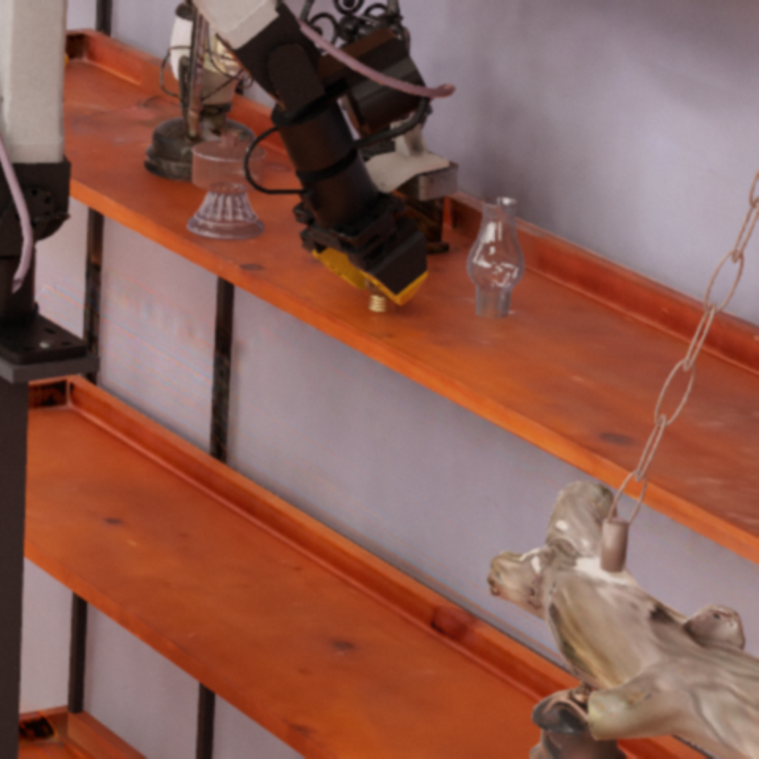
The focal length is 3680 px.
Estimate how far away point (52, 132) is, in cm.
299.3
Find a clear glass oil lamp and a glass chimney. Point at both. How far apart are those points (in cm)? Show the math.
Clear glass oil lamp: pixel (223, 163), depth ≈ 334.3 cm
Glass chimney: pixel (494, 291), depth ≈ 316.0 cm
Gap across the image ≈ 26.3 cm
Depth gap = 334.3 - 316.0 = 18.3 cm
Distance = √(gap across the image² + depth gap²) = √(26.3² + 18.3²) = 32.0 cm
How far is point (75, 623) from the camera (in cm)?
420.9
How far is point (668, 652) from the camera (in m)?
2.623
